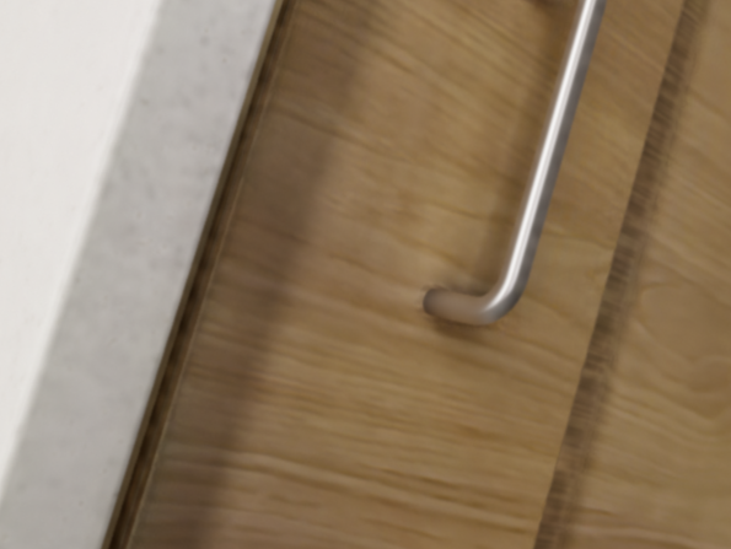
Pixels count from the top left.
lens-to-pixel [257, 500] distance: 27.8 centimetres
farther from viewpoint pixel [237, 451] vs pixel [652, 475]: Pixel [652, 475]
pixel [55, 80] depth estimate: 26.5 centimetres
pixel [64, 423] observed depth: 23.3 centimetres
